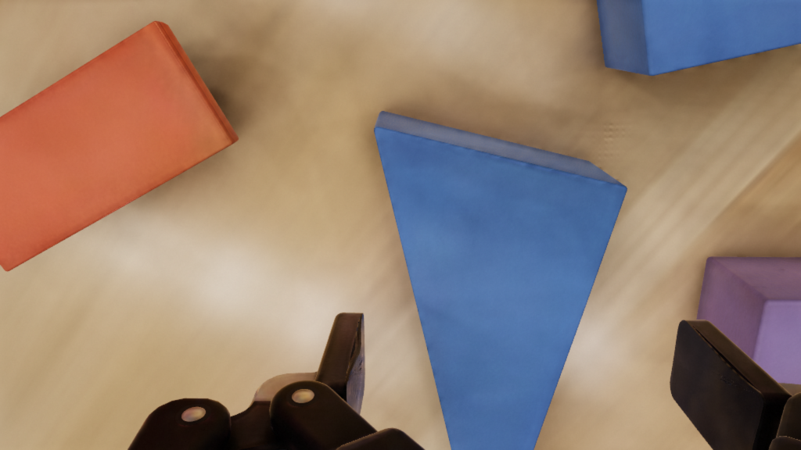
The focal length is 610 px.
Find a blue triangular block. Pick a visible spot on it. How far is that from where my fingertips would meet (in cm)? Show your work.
Where the fingertips would meet: at (509, 329), depth ~ 16.7 cm
Blue triangular block: at (479, 241), depth ~ 17.6 cm
Ahead = object depth - fingertip depth = 17.6 - 16.7 = 0.9 cm
Right of the fingertips ~ -0.7 cm
Down from the fingertips ~ -2.4 cm
Total distance = sqrt(ahead**2 + right**2 + down**2) = sqrt(0.9**2 + (-0.7)**2 + (-2.4)**2) = 2.7 cm
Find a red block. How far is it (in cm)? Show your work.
Pixel: (73, 135)
Opposite edges: (50, 86), (122, 206)
Size in the image = sqrt((122 - 50)**2 + (206 - 86)**2) = 140 px
Physical size ~ 3.6 cm
Depth = focal length * physical size / size in the image = 610 * 3.6 / 140 = 15.7 cm
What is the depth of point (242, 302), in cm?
22.4
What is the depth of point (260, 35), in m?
0.20
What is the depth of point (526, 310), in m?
0.18
